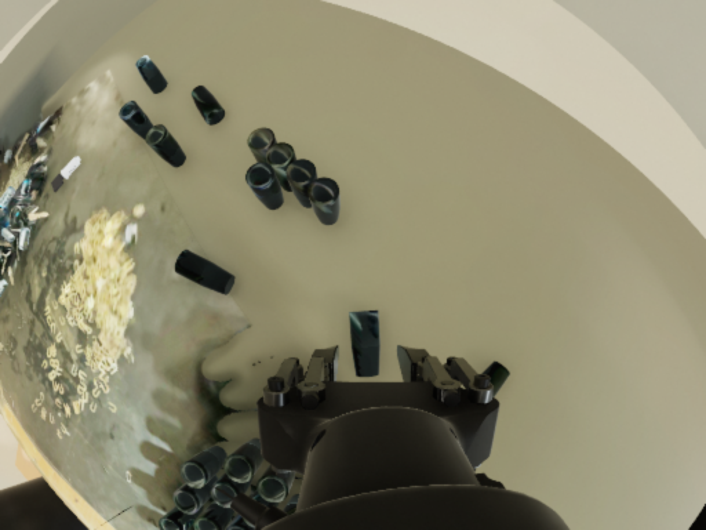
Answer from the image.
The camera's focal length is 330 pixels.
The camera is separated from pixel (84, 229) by 29.5 cm.
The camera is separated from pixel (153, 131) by 26.5 cm.
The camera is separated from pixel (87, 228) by 29.1 cm.
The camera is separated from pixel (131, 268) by 28.4 cm.
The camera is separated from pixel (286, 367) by 13.7 cm.
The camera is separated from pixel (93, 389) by 25.7 cm.
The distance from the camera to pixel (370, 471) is 5.9 cm.
